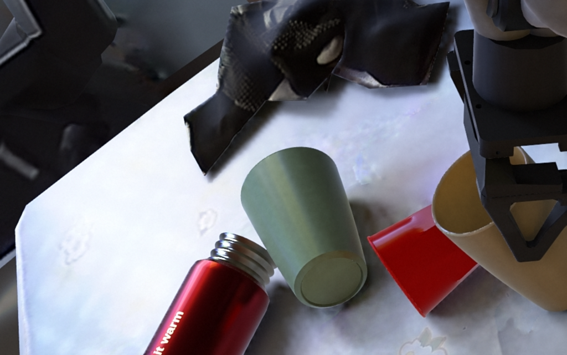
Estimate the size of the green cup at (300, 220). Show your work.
Real size: about 11.9 cm
Edge pixels: (277, 150), (329, 307)
Size in pixels = sqrt((329 - 277)^2 + (307 - 150)^2) = 165 px
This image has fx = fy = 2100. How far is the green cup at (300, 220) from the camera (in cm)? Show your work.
Depth = focal length * real size / size in pixels = 2100 * 11.9 / 165 = 151.5 cm
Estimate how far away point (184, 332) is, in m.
1.446
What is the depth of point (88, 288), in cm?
165.9
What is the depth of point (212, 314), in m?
1.451
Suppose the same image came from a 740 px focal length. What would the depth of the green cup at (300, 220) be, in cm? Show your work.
Depth = focal length * real size / size in pixels = 740 * 11.9 / 165 = 53.4 cm
